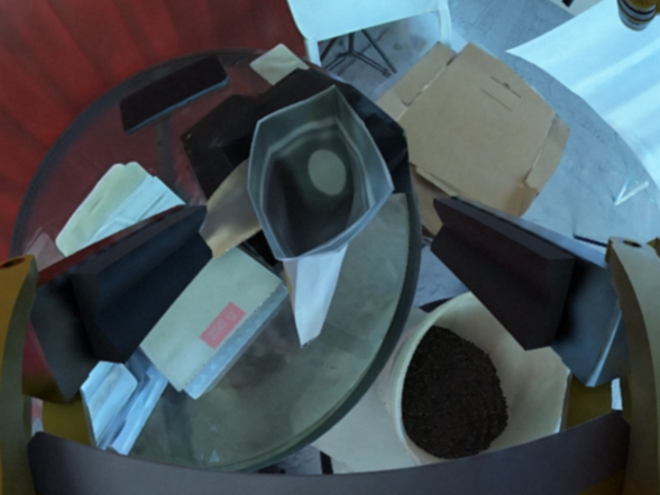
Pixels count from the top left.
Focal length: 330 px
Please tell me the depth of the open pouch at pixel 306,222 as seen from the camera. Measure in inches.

8.6 inches

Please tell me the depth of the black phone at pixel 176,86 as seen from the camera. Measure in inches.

15.7 inches

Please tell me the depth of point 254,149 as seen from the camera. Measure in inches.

5.1 inches

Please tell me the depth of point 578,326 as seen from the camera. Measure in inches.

2.0 inches

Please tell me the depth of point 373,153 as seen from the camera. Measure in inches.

5.2 inches

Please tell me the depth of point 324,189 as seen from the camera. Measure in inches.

7.1 inches

